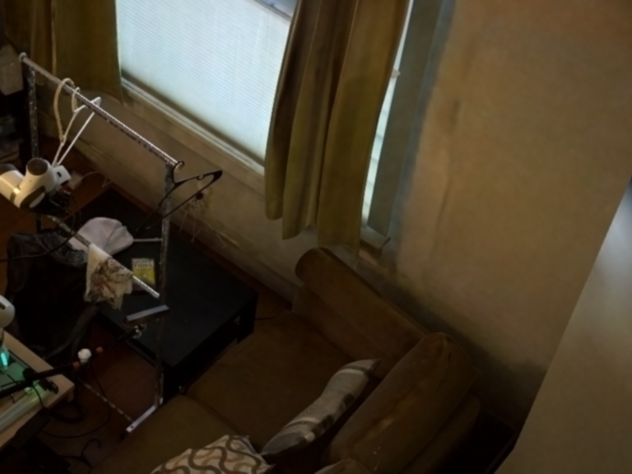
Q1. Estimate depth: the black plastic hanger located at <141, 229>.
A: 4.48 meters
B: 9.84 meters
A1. A: 4.48 meters

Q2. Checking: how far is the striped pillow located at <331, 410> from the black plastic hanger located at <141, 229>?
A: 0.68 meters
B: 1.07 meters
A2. B: 1.07 meters

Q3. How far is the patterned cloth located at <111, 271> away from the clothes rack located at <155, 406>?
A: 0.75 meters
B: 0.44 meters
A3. A: 0.75 meters

